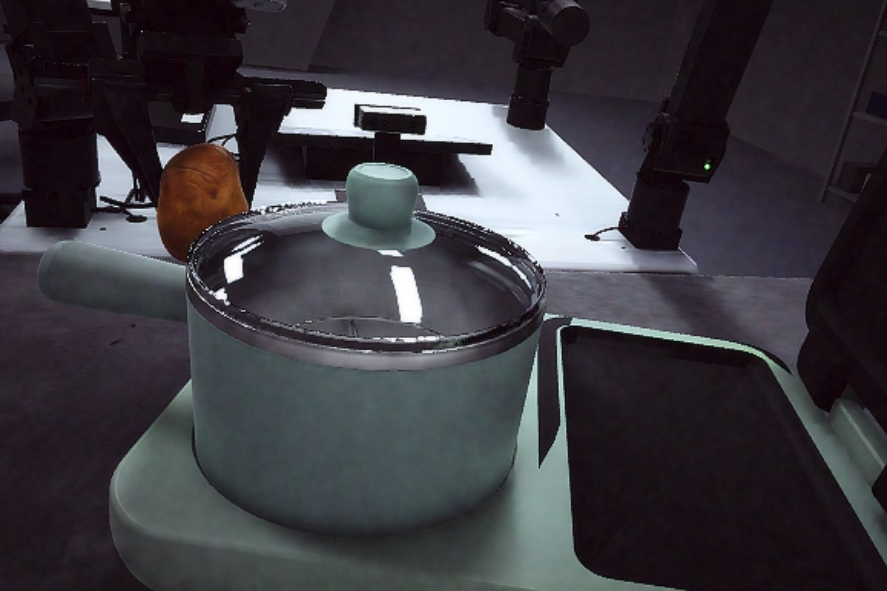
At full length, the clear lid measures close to 15.4 cm.
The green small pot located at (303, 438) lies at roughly 27.8 cm from the camera.
